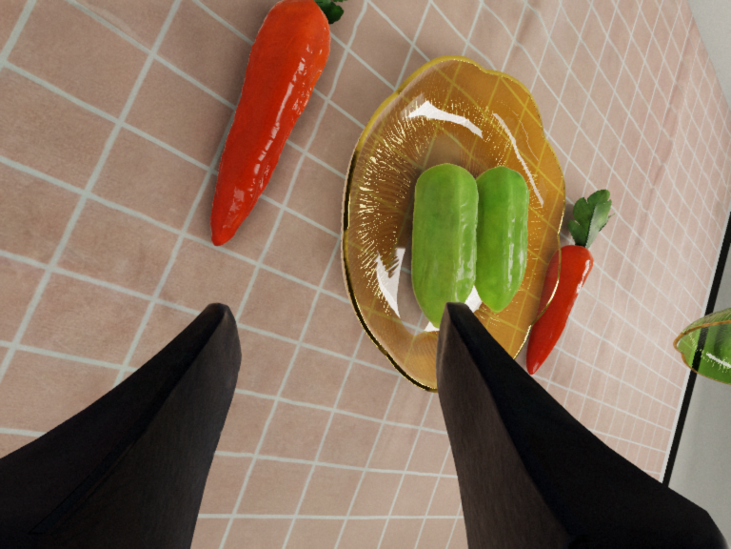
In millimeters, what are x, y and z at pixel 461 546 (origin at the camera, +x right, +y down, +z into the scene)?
(96, 274, 404)

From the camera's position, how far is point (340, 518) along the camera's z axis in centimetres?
31.0

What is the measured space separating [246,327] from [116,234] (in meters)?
0.09

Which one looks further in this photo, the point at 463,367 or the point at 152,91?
the point at 152,91

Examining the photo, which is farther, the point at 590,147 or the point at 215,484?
the point at 590,147

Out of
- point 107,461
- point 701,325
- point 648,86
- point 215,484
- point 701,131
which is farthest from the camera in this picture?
point 701,131

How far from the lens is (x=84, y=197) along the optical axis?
19.7 centimetres

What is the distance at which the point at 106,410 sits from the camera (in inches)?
2.92

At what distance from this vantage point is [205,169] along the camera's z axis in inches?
8.95

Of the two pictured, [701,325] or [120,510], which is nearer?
[120,510]

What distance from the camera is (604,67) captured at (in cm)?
46.6

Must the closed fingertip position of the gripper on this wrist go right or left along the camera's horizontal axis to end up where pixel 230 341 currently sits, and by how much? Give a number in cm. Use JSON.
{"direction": "left", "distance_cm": 3.0}

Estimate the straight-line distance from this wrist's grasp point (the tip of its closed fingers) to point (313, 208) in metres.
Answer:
0.16

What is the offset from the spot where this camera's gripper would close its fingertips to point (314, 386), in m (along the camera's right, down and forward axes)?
(-0.029, 0.062, 0.167)

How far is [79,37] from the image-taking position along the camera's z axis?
0.19 m

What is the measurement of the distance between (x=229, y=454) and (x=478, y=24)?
382 mm

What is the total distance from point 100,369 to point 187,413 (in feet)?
0.52

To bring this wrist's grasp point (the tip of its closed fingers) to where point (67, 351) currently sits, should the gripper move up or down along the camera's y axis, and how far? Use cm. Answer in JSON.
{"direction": "down", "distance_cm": 2.1}

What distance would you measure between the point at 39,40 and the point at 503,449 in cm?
24.5

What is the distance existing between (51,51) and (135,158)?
5.4 cm

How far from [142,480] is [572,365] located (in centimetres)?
52.1

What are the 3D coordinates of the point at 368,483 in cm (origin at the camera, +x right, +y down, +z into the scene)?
(0.3, 16.7, 32.1)

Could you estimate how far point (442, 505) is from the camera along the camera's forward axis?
1.246 ft

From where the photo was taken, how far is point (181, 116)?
0.22 metres

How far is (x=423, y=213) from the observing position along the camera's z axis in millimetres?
290

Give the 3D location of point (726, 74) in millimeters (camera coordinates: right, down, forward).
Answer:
(601, -332, 668)

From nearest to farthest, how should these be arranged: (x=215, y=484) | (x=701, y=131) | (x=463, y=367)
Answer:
1. (x=463, y=367)
2. (x=215, y=484)
3. (x=701, y=131)
